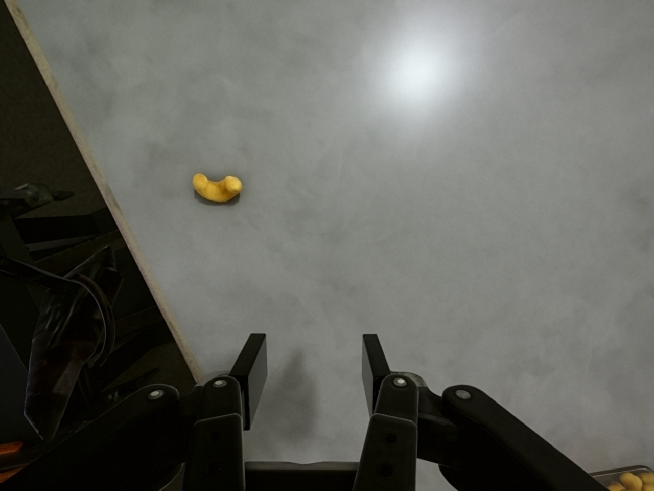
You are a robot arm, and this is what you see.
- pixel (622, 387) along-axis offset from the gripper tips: 12.7cm.
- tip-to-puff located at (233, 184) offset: 6.5cm left, then 8.1cm up, then 10.1cm forward.
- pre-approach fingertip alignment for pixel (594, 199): 23.4cm right, then 7.0cm up.
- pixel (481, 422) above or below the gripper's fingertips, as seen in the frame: Below.
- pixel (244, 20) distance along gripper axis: 13.2cm.
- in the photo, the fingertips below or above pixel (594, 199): Below.
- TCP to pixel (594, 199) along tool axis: 13.1cm.
